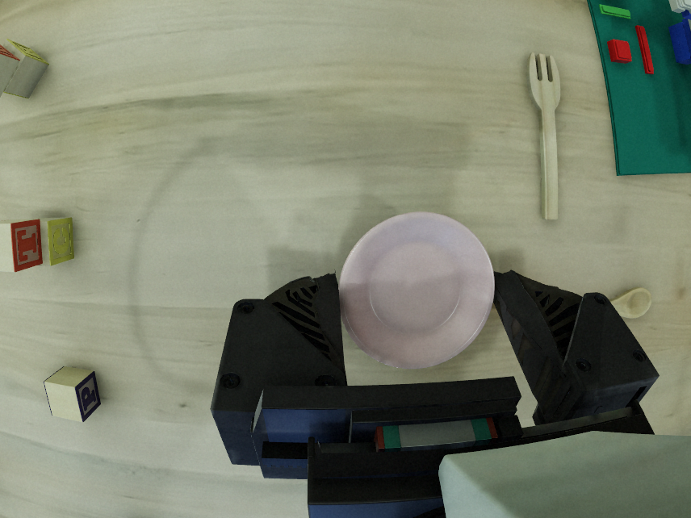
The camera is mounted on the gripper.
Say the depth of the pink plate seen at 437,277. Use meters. 0.202 m
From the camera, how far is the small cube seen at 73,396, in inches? 8.9 in
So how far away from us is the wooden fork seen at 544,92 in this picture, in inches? 9.1 in
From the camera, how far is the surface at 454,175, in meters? 0.244 m
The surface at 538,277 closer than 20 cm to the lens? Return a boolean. false
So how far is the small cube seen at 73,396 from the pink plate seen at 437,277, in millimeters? 251 mm
